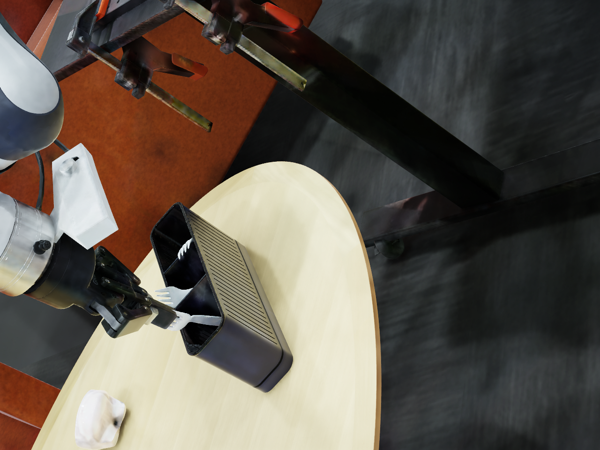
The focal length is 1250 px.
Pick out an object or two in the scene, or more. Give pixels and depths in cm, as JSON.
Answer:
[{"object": "white fork", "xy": [178, 326], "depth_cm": 135.1}]

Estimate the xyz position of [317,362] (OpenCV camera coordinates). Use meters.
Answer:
(0.019, 0.152, 1.372)

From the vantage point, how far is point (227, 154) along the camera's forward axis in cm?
251.9

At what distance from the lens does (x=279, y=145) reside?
109.83 inches

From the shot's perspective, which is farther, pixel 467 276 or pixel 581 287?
pixel 467 276

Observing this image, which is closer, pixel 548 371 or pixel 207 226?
pixel 207 226

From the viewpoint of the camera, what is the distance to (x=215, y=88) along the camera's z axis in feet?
8.115

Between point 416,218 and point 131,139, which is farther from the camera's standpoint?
point 131,139

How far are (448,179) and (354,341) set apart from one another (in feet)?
2.334

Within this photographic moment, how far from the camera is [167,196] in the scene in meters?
2.470

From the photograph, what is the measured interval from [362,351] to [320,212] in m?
0.239

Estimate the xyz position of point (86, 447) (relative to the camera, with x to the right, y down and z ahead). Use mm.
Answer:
(-273, 285, 1597)

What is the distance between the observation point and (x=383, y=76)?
2.601m

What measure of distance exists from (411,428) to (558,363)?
29.4cm

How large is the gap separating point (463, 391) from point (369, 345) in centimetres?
70.4

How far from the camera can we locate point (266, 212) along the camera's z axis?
1597 millimetres

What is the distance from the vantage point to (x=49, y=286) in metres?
1.213

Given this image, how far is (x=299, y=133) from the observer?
2745 millimetres
